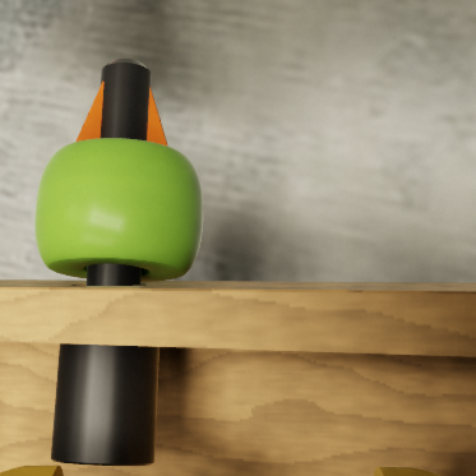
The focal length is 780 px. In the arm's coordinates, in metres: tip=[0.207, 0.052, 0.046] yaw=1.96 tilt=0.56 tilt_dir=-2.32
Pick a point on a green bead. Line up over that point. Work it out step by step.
Green bead: at (153, 227)
Spot straight below the gripper: (288, 410)
Error right in the picture: about -0.016 m
Error up in the picture: about 0.032 m
Picture right, in the arm's axes = (cos(yaw), sin(yaw)) = (cos(1.96), sin(1.96)) = (-0.379, 0.925)
Picture up, in the arm's axes = (-sin(yaw), cos(yaw)) = (-0.925, -0.379)
Move = error right * picture right + error up * picture up = -0.016 * (-0.379, 0.925) + 0.032 * (-0.925, -0.379) = (-0.024, -0.027) m
Target = tip + move = (0.207, 0.052) + (-0.024, -0.027) = (0.183, 0.025) m
Length of the move = sqrt((-0.024)^2 + (-0.027)^2) = 0.036 m
Lined up already (within 0.02 m)? 0.036 >= 0.02, so no
